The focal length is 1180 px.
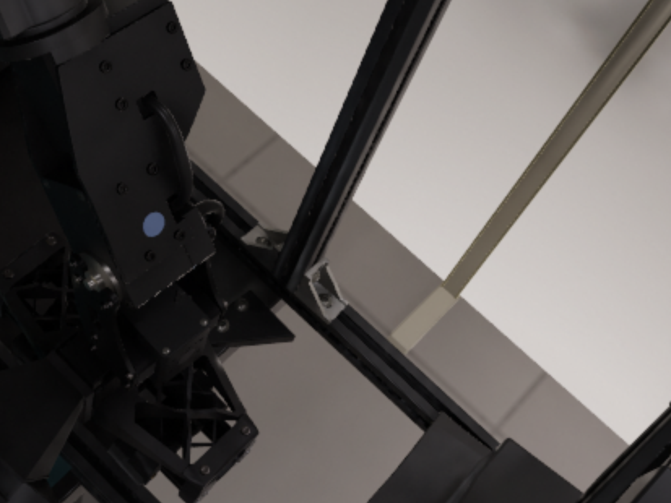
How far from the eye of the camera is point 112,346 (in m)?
0.498

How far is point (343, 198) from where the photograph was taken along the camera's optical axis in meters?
0.632

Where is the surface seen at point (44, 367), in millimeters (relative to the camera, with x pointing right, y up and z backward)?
(-131, -52, -526)

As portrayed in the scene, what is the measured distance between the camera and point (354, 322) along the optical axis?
2.379ft

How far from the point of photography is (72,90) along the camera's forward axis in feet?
1.396

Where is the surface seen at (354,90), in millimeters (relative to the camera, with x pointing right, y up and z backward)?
(9, 76, -558)

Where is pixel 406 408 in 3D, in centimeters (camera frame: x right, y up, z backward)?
(4.3, -9.5, -72.1)

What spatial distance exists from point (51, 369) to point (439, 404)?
27.4cm

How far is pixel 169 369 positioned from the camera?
1.692ft

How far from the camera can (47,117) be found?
0.448m

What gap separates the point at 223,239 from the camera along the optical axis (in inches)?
29.33

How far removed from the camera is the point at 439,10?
0.508m

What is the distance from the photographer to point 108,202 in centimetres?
44.5
